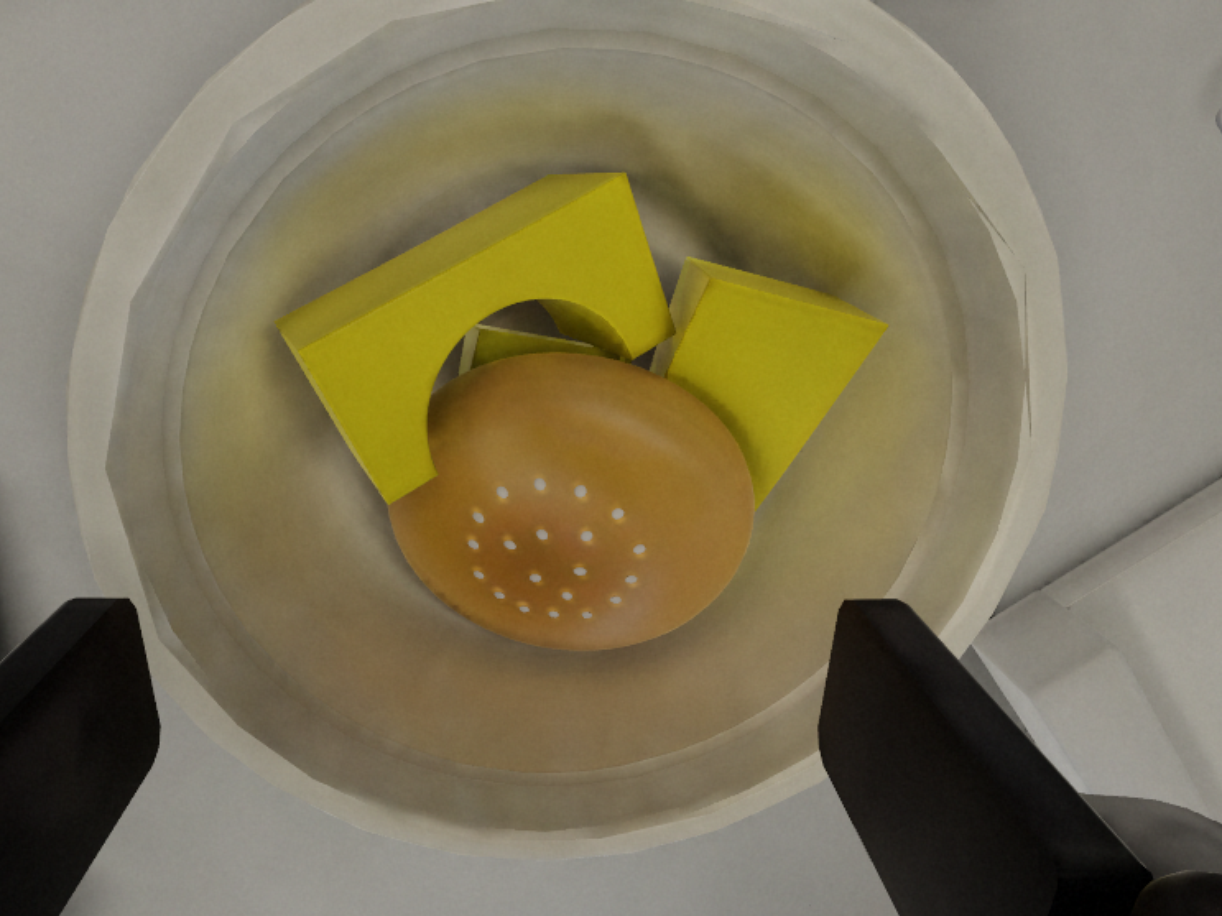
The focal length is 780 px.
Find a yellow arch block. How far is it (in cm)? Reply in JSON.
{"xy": [467, 267], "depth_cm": 11.9}
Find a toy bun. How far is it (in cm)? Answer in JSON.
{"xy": [619, 505], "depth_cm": 13.8}
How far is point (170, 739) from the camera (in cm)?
20.6
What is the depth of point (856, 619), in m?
0.08
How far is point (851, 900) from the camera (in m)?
0.25
